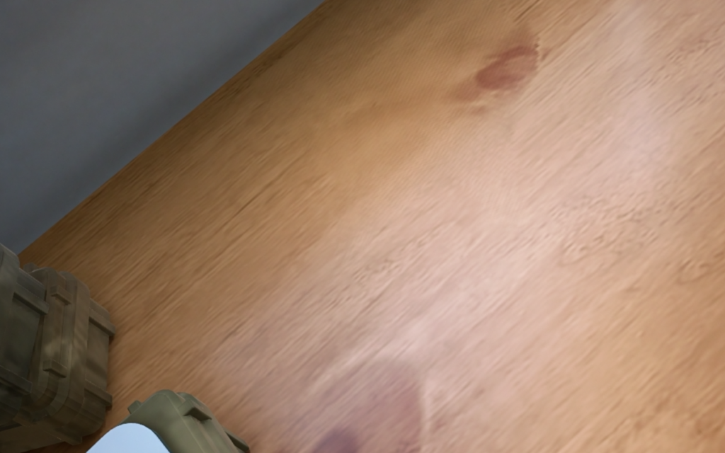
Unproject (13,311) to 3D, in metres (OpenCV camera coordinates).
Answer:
(-0.135, 0.033, 0.328)

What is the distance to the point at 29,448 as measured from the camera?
1.195ft

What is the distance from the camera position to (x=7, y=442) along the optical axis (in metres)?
0.356

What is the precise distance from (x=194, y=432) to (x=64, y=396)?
75 mm

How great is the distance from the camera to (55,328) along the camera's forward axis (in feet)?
1.131

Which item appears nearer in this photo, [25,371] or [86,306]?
[25,371]

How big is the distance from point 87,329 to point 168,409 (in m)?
0.083

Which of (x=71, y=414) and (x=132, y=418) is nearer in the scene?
(x=132, y=418)

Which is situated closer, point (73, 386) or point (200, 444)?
point (200, 444)

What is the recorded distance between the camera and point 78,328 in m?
0.355

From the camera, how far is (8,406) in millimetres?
317

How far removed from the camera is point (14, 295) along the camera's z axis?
32.9cm

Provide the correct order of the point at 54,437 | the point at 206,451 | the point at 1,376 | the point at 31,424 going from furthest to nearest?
the point at 54,437 → the point at 31,424 → the point at 1,376 → the point at 206,451

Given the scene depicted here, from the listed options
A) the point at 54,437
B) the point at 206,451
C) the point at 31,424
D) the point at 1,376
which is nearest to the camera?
the point at 206,451

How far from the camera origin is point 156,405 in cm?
30.0

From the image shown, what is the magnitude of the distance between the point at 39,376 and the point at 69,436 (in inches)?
1.49

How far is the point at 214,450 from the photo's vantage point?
287mm

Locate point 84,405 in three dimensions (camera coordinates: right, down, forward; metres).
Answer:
(-0.114, 0.073, 0.350)

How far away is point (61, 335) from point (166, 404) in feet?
0.246

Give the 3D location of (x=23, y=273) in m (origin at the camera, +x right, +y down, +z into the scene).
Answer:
(-0.135, 0.019, 0.339)

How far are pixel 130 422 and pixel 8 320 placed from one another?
0.222 ft

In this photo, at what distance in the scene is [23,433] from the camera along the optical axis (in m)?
0.342
